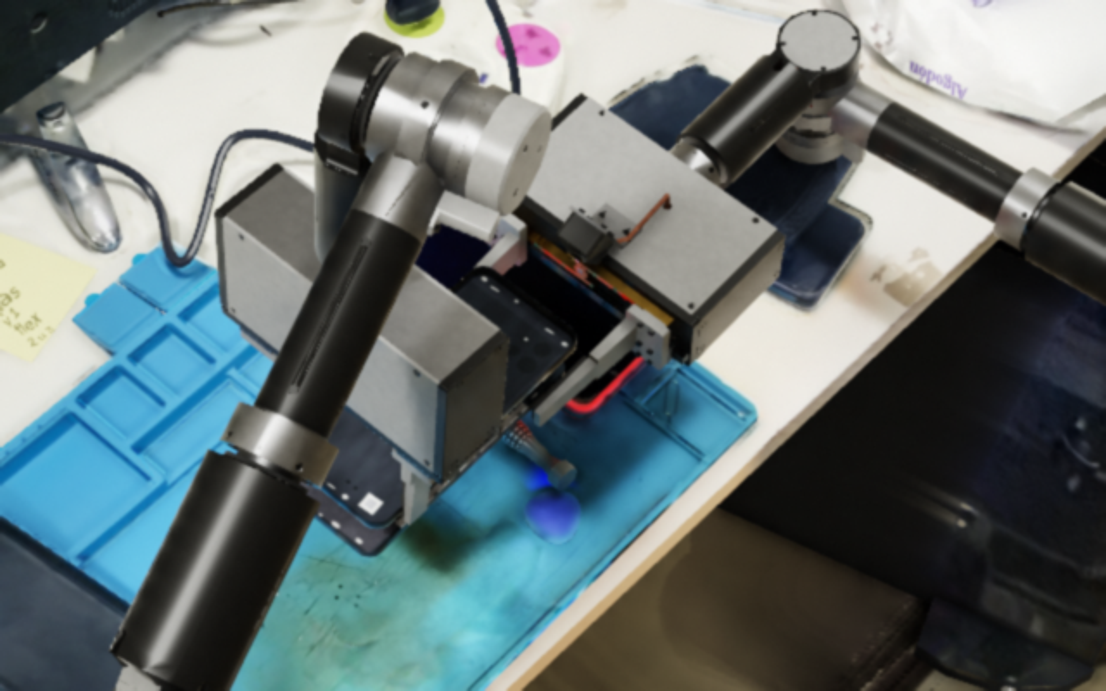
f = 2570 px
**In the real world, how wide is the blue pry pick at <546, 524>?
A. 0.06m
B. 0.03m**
B

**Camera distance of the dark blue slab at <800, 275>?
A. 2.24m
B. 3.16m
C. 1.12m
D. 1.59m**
D

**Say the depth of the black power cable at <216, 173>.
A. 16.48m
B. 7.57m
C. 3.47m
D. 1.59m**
D

